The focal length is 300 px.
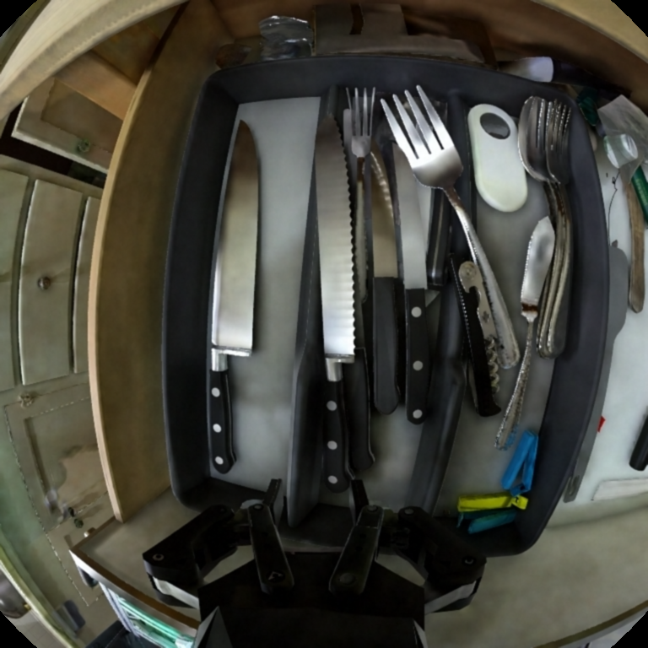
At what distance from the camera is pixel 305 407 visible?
20.5 centimetres

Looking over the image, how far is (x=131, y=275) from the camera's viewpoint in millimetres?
197

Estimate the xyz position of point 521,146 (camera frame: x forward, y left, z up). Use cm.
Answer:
(17.9, -16.5, 14.8)

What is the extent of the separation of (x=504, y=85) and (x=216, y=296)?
30.5cm

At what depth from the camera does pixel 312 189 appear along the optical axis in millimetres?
222

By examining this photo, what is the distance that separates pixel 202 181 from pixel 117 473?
25.8 centimetres

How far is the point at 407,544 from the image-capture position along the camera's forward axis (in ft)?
0.388

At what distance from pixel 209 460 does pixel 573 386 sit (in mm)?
332

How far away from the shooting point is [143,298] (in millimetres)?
215

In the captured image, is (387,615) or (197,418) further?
(197,418)

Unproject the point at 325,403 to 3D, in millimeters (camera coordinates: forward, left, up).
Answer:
(215, -1, -59)

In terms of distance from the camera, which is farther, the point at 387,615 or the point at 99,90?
the point at 99,90

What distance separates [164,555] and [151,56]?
348 mm

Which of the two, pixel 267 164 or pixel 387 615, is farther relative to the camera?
pixel 267 164

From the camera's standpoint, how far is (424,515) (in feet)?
0.397

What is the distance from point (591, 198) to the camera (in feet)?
0.500

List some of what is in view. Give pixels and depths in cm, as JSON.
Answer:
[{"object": "spreader", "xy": [542, 251], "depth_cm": 17.9}, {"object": "bread knife", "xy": [326, 139], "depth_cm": 20.1}]

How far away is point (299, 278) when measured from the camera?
0.761 feet
